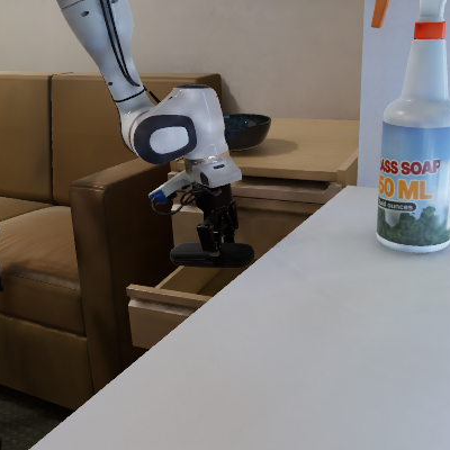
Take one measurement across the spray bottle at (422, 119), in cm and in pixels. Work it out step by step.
True size ≈ 22.9 cm
Edge pixels: (413, 251), (429, 39)
Size in the image = √((429 − 413)² + (251 − 39)²) = 213 px
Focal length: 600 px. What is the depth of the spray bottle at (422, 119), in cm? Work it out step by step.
Distance from the camera = focal length × true size / size in the image = 600 × 22.9 / 213 = 64.5 cm
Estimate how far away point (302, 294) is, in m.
0.597
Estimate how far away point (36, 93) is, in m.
2.062
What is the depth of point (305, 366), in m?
0.479
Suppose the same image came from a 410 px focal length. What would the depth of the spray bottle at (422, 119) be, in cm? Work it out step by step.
Distance from the camera = focal length × true size / size in the image = 410 × 22.9 / 213 = 44.1 cm
